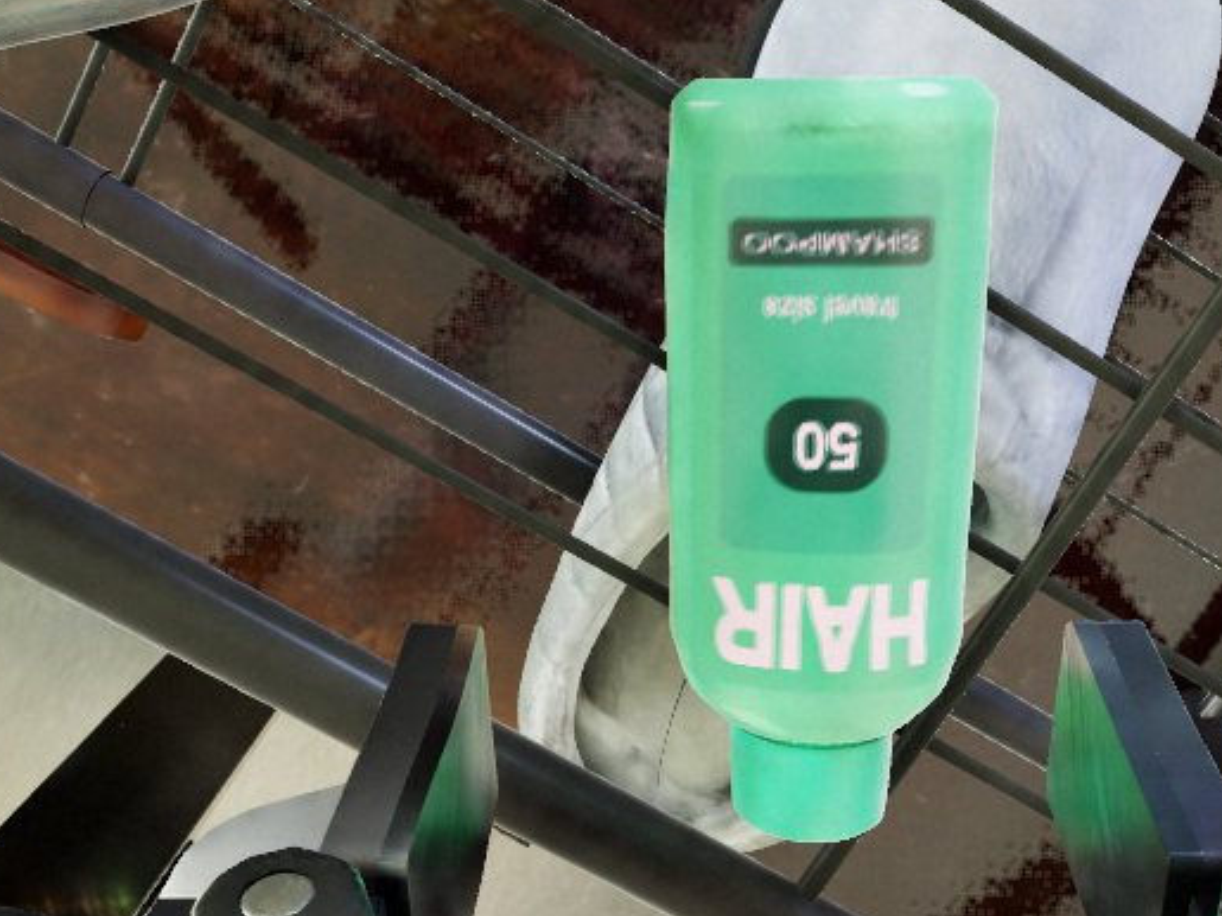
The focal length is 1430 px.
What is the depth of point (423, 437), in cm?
52.0
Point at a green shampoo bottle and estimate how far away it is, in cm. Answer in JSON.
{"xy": [788, 447], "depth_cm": 17.3}
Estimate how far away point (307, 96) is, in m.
0.482
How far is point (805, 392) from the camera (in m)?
0.170
